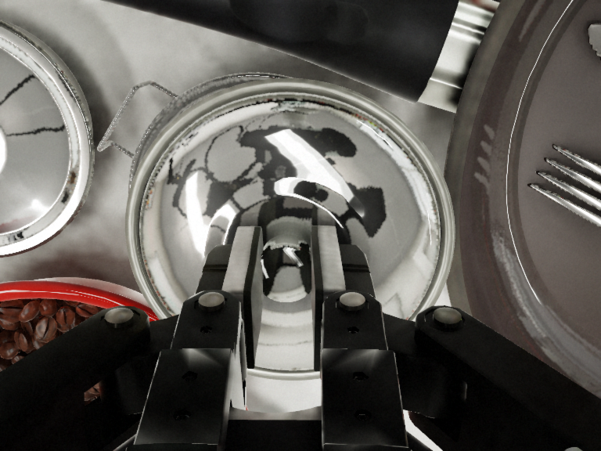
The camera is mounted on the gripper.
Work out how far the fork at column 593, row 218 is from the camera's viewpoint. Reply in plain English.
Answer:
About 27.5 centimeters.
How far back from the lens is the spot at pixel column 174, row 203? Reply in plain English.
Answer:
It's roughly 17.9 centimeters from the lens.
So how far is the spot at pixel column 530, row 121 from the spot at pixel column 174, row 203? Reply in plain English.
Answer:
Approximately 16.5 centimeters.
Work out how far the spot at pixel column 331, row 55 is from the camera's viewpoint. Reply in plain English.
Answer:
Roughly 20.1 centimeters from the viewpoint.
